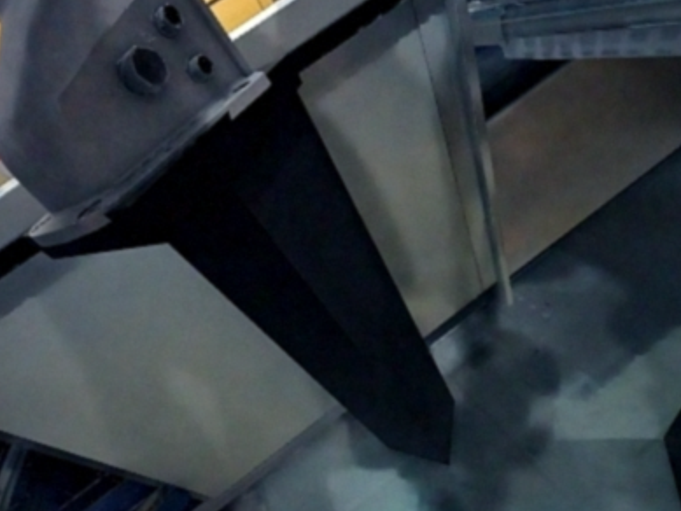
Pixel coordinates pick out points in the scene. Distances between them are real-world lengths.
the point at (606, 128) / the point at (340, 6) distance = 75.5 centimetres.
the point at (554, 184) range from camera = 81.4 centimetres.
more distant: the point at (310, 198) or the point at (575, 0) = The point at (575, 0).
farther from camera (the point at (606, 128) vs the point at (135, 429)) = The point at (606, 128).
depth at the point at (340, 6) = 38.4 centimetres.
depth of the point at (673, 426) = 57.0 centimetres.
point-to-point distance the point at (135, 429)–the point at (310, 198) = 56.6 centimetres.
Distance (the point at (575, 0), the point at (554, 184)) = 48.2 centimetres.
